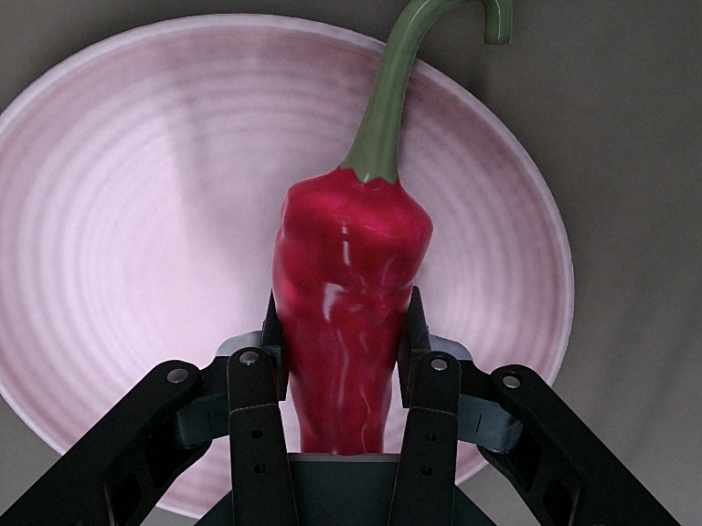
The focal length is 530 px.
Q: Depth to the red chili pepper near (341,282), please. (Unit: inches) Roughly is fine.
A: Depth: 5 in.
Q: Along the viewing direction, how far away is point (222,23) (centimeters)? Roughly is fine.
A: The camera is 13 cm from point (222,23).
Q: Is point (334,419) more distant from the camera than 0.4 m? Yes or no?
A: No
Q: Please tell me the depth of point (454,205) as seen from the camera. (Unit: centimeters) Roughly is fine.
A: The depth is 18 cm.
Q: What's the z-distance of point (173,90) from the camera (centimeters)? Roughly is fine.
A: It's about 15 cm away.
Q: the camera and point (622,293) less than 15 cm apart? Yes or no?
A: No
